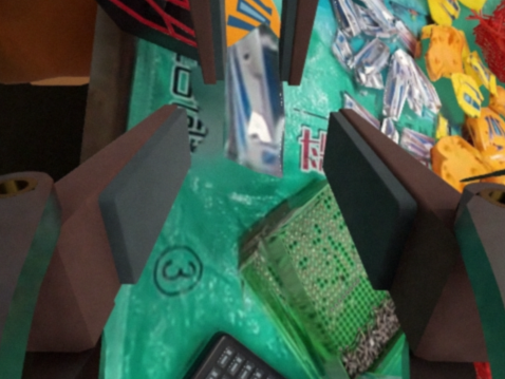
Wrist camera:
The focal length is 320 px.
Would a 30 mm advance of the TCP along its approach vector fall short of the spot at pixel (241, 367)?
Nope.
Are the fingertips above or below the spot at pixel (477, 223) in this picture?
Above.
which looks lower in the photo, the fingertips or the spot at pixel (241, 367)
The spot at pixel (241, 367).
